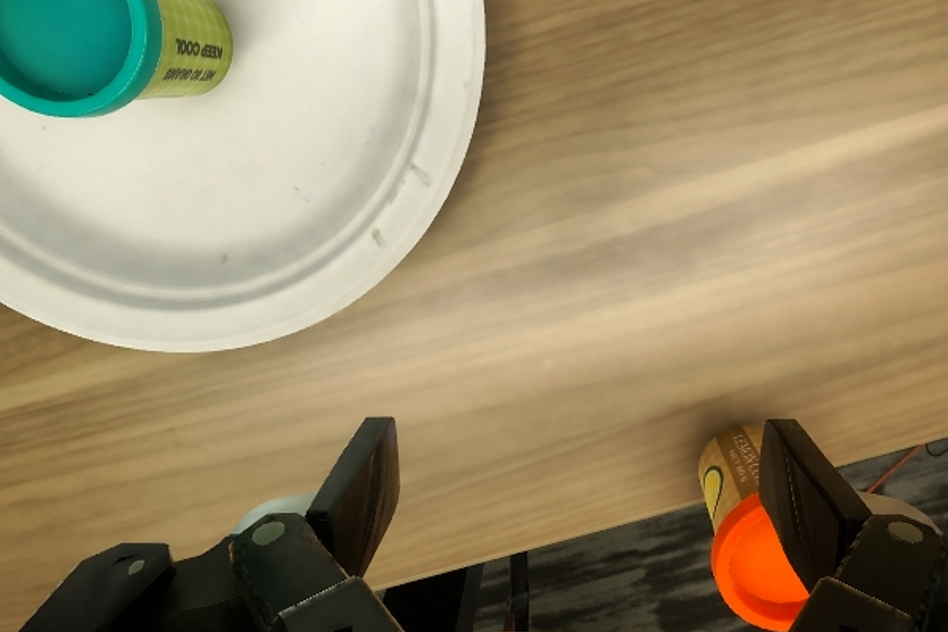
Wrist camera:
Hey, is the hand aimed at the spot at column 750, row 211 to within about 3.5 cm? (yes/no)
no
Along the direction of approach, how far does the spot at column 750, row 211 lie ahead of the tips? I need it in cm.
8.1
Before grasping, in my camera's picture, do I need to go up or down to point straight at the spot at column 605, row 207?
up
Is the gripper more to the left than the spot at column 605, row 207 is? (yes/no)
yes
